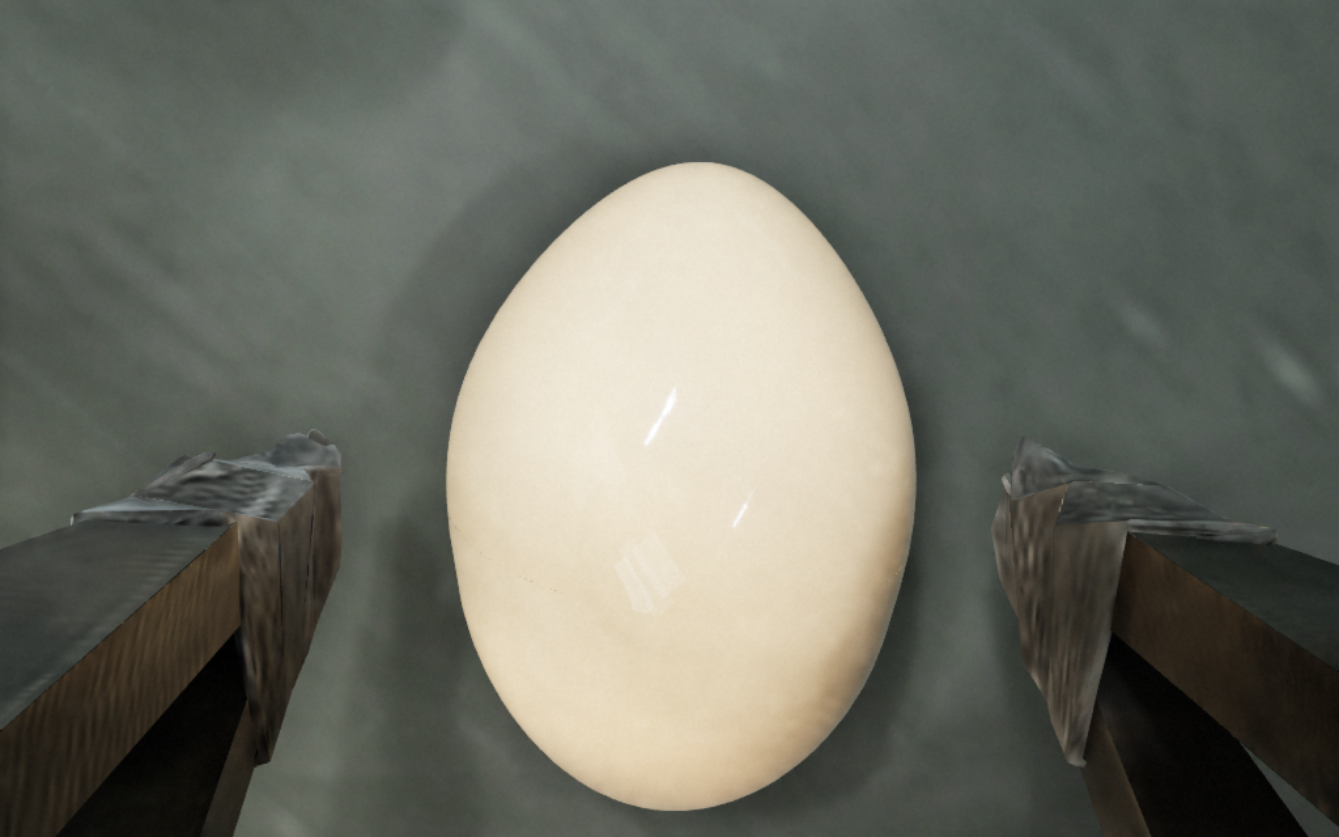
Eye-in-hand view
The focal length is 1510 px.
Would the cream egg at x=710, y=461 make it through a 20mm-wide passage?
No
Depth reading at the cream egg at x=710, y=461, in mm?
122mm
